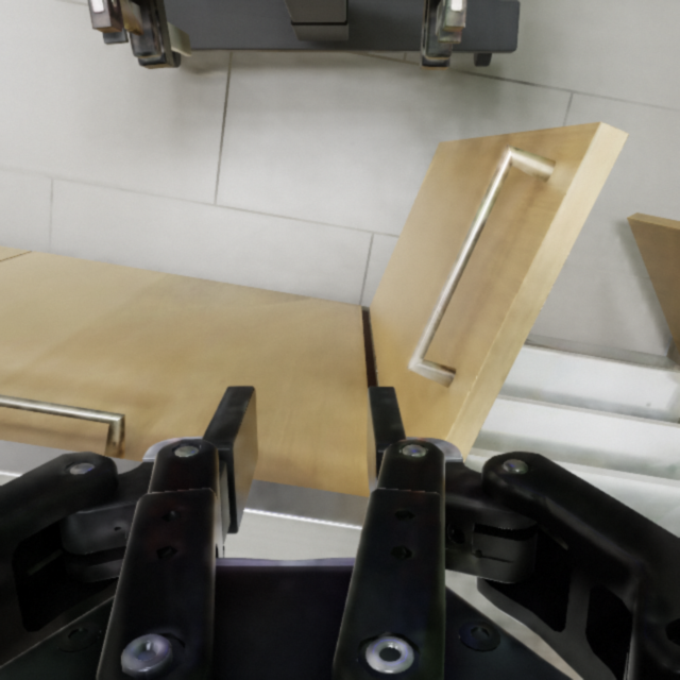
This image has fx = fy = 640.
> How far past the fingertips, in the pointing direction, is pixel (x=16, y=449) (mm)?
approximately 229 mm
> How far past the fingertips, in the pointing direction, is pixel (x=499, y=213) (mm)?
approximately 368 mm
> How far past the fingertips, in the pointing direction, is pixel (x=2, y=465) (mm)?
approximately 207 mm
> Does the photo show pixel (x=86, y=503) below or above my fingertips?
below
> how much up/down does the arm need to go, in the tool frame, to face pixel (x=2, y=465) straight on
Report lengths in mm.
122 mm down
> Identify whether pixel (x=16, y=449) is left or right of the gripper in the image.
left
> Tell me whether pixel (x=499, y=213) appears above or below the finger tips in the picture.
above
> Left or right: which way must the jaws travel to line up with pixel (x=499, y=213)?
right
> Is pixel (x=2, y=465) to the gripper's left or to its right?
left
